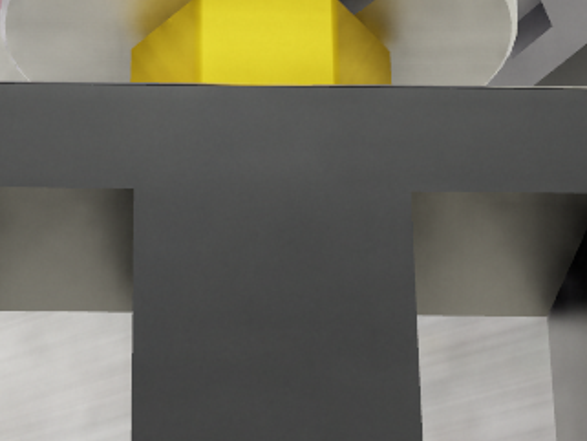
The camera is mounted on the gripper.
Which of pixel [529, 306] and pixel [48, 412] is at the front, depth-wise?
pixel [529, 306]
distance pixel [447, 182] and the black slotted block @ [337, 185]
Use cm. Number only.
0.5
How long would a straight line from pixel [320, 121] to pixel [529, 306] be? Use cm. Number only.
1.9
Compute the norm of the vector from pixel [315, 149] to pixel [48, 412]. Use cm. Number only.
15.1
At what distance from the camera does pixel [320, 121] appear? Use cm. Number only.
10.8
